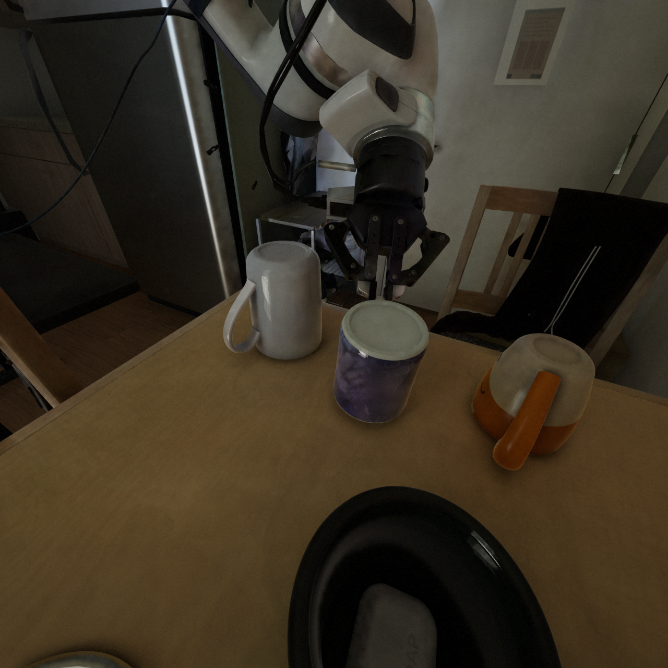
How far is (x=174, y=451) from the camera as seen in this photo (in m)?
0.266

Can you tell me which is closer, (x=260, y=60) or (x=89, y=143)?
(x=260, y=60)

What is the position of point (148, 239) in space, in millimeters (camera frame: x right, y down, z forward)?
(-916, -465, 1464)

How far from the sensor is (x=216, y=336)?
1.315 feet

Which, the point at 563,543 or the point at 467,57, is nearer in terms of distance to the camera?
the point at 563,543

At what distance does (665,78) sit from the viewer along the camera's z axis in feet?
3.390

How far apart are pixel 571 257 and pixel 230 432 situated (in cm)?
97.6

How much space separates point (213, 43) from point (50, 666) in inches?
56.16

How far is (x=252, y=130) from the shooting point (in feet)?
4.049

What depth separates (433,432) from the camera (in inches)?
11.48

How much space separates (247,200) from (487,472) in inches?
54.52

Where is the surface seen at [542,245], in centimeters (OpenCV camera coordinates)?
(59.3, -25.3, 84.4)

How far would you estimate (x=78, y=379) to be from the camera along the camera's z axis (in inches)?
53.46

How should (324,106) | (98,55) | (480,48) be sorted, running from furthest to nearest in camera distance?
(480,48) → (98,55) → (324,106)

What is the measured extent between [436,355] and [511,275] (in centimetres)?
70.5

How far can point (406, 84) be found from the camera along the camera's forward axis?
0.294 m

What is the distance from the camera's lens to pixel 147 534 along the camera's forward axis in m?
0.214

